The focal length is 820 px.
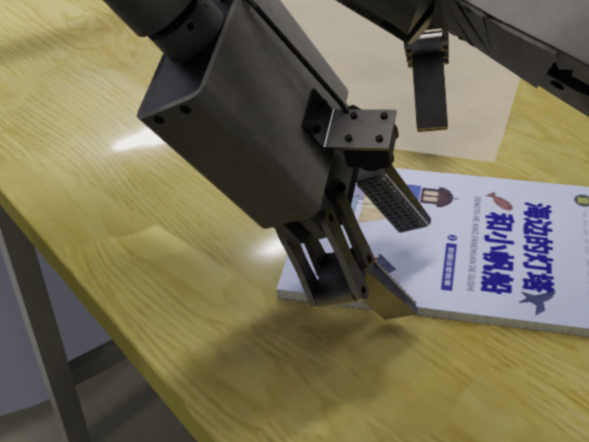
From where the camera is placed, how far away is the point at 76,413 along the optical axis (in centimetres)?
129.3

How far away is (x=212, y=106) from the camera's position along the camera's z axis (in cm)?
36.6

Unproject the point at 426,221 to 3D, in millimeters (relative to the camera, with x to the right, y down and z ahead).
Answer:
(85, 0, 529)

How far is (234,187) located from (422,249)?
188 millimetres

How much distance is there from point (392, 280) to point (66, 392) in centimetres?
90.9

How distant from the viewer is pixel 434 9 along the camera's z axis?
0.999 feet

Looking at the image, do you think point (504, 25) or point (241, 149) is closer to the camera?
point (504, 25)

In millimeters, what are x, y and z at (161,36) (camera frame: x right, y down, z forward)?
(-62, -85, 383)

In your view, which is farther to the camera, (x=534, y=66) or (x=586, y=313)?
(x=586, y=313)

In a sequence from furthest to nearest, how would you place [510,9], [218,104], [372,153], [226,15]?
[372,153] → [226,15] → [218,104] → [510,9]

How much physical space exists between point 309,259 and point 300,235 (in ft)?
0.357

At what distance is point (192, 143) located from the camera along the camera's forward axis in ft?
1.271

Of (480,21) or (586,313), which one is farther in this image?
(586,313)

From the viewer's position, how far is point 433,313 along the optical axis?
512mm

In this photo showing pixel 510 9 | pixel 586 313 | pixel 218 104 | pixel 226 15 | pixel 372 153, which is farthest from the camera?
pixel 586 313

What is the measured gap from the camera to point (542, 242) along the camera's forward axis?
1.815ft

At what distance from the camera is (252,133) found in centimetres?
38.3

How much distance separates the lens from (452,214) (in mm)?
579

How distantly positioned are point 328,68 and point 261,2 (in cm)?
6.0

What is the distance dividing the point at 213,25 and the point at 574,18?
0.172 meters

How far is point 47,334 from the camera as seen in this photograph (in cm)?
118.2

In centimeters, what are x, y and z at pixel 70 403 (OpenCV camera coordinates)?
(-34.7, 28.3, 127.5)
